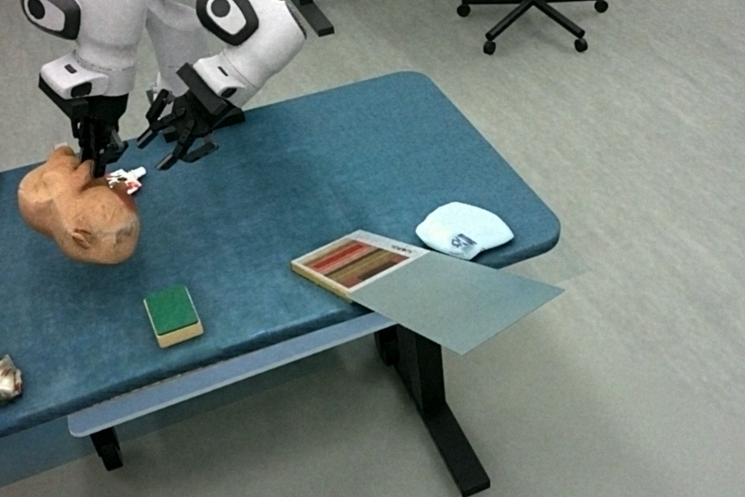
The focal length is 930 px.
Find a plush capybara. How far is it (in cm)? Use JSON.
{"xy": [110, 236], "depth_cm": 145.6}
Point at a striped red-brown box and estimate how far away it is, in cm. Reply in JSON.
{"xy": [364, 275], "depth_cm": 155.3}
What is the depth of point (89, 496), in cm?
213.8
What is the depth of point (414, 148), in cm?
188.9
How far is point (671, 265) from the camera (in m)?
2.67
